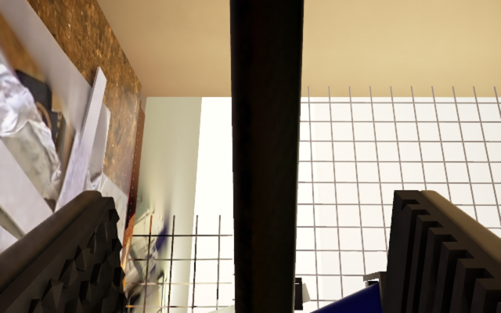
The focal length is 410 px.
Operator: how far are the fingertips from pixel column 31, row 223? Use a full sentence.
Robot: Distance from the claw tips to pixel column 31, row 223 is estimated at 16.7 in.
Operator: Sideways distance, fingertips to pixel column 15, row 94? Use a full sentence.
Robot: The arm's lateral step to align the jaws with pixel column 15, row 94 is 8.6 in to the left.
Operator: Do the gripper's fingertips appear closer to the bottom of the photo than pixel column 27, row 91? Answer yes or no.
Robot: Yes.
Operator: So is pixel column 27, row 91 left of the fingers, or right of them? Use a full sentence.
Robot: From the hand's current position, pixel column 27, row 91 is to the left.
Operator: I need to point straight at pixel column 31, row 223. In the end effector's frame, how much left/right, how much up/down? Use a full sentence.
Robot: The in-plane displacement from the gripper axis to pixel column 31, row 223 amounts to 9.2 in to the left and 5.8 in down.
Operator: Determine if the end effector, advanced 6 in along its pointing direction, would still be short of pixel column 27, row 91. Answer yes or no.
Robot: yes
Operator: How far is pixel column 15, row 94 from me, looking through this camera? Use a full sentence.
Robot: Relative to the camera, pixel column 15, row 94 sits at a depth of 14.6 in.
